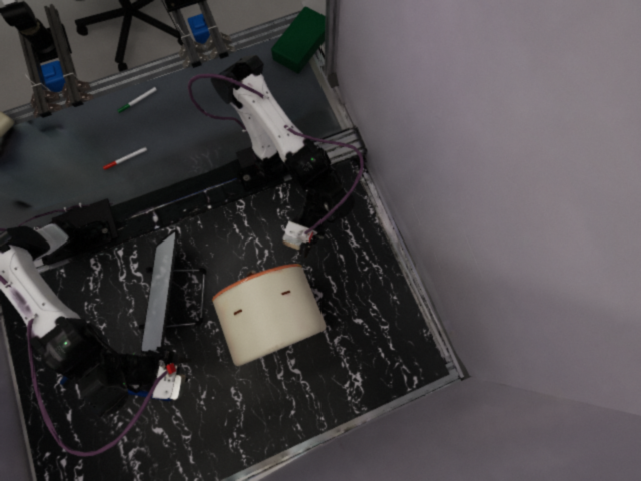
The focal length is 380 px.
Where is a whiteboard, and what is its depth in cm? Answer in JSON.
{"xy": [166, 260], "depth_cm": 97.1}
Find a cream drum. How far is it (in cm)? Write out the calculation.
Position in the image: (261, 328)
Edge pixels: (222, 327), (312, 290)
Size in pixels = sqrt((312 - 222)**2 + (327 - 290)**2) = 97 px
Actual size ~ 22.6 cm
Depth = focal length * actual size / size in pixels = 380 * 22.6 / 97 = 88.5 cm
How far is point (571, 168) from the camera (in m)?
0.498
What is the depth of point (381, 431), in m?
0.891
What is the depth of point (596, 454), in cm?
45.9
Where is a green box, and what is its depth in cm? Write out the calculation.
Position in the image: (294, 54)
Edge pixels: (282, 64), (321, 14)
Size in pixels = sqrt((321 - 282)**2 + (64 - 14)**2) = 63 px
Actual size ~ 21.6 cm
Depth = focal length * actual size / size in pixels = 380 * 21.6 / 63 = 130.3 cm
